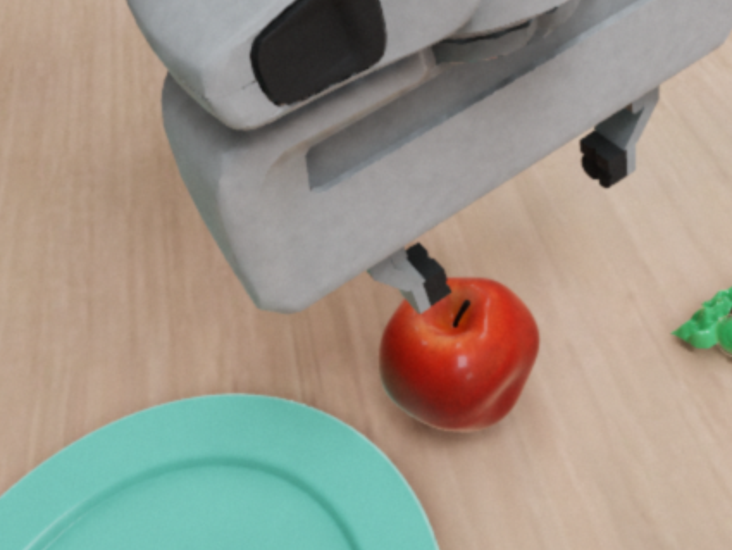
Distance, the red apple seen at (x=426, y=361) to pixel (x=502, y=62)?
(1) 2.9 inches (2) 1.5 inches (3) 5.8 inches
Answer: 3
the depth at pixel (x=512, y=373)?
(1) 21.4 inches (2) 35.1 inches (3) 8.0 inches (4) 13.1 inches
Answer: 4
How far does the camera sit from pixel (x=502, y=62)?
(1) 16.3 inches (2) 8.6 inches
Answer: 2
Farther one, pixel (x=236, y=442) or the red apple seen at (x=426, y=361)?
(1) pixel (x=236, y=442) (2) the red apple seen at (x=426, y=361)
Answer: 1
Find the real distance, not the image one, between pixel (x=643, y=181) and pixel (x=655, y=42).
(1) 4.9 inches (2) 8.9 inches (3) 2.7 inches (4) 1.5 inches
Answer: 2
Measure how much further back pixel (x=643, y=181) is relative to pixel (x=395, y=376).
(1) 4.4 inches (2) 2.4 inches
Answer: 1
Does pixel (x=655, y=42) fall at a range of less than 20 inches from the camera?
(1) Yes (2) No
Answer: 1
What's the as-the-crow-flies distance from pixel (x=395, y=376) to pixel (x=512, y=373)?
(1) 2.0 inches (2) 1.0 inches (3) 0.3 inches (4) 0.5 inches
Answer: 1
